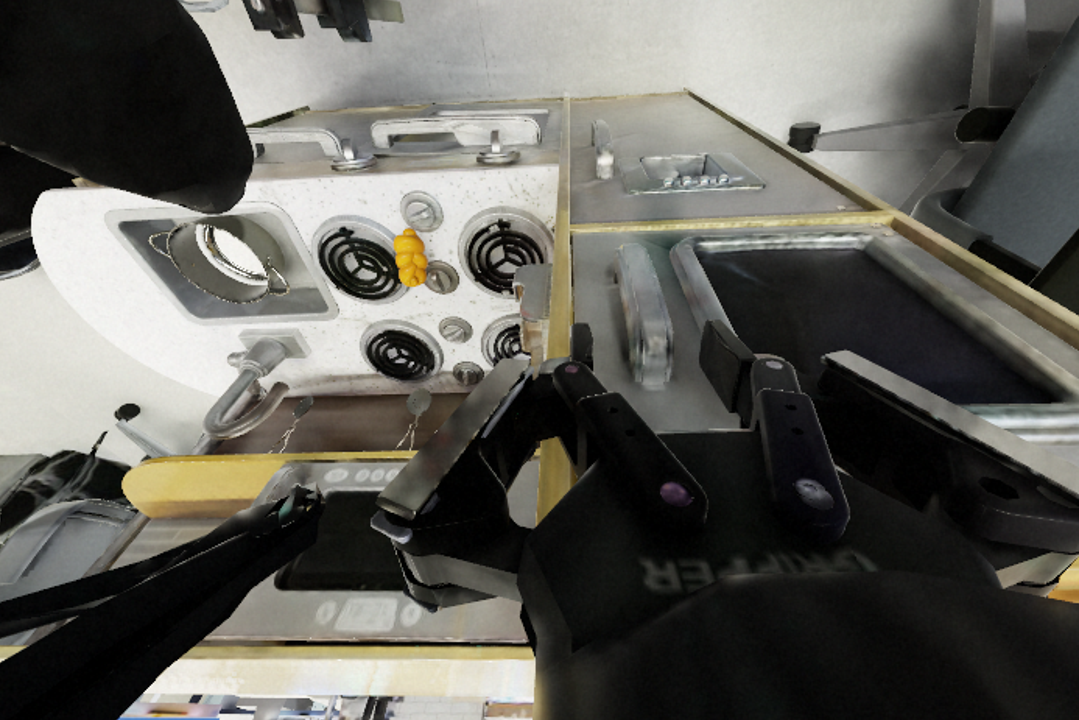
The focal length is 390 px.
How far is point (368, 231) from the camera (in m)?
0.509
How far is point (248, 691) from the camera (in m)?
0.386
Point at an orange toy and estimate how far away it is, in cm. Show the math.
Location: (405, 259)
Endpoints: (405, 229), (416, 286)
Span in the image = sqrt((416 - 405)^2 + (286 - 229)^2) = 58 px
True span ≈ 7.6 cm
Distance from the camera = focal length * true span / span in the image = 390 * 7.6 / 58 = 51.1 cm
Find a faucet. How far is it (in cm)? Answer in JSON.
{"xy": [217, 415], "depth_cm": 51.7}
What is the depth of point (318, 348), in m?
0.650
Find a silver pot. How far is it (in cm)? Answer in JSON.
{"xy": [228, 242], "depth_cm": 59.8}
